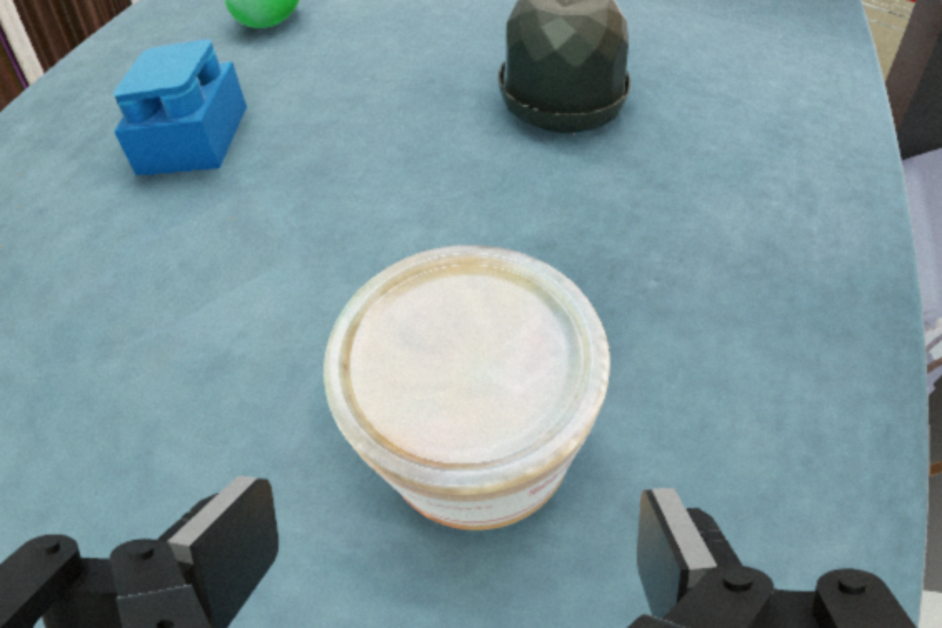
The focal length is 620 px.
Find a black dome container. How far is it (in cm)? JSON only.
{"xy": [552, 65], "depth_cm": 32.5}
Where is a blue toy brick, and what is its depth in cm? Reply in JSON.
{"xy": [177, 114], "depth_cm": 31.3}
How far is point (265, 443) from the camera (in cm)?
22.9
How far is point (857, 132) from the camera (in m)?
0.370
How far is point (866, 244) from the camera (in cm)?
30.3
